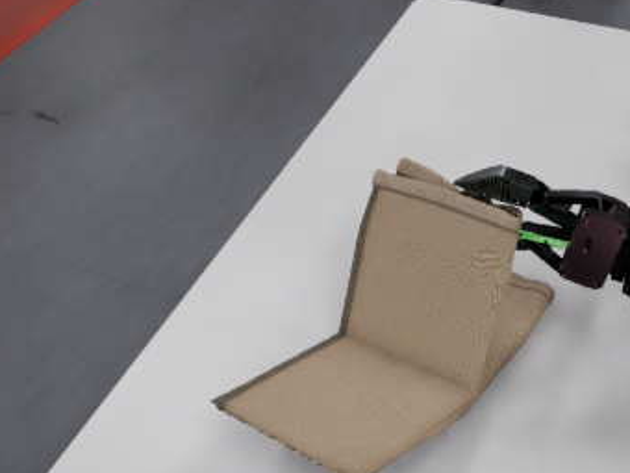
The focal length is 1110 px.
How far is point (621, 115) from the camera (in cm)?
155.5
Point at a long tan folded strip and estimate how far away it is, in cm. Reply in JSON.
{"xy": [425, 230], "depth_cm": 111.0}
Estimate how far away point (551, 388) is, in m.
1.16
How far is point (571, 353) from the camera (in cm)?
119.9
